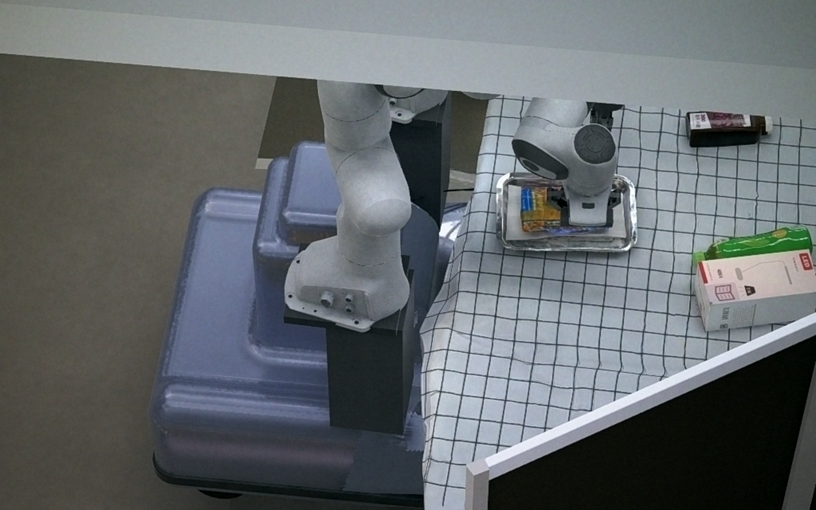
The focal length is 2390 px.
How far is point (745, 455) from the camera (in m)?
3.17
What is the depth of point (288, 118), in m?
5.54
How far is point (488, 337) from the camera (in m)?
4.24
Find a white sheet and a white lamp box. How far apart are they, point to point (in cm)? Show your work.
White sheet: at (512, 228), depth ≈ 438.8 cm
White lamp box: at (740, 285), depth ≈ 421.0 cm
Difference in the image plane ≈ 40.8 cm
Depth difference = 438.8 - 421.0 = 17.8 cm
Distance = sqrt(difference in the image plane^2 + depth difference^2) = sqrt(40.8^2 + 17.8^2) = 44.5 cm
